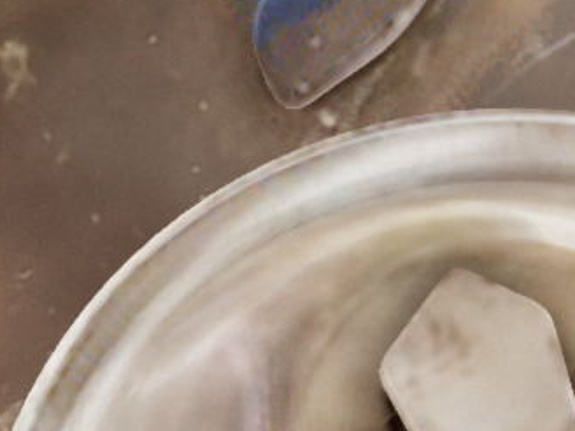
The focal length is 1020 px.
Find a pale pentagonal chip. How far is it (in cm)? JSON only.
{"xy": [467, 409], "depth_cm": 17.5}
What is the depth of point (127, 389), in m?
0.141
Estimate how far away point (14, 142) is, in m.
0.242
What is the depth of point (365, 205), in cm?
13.4
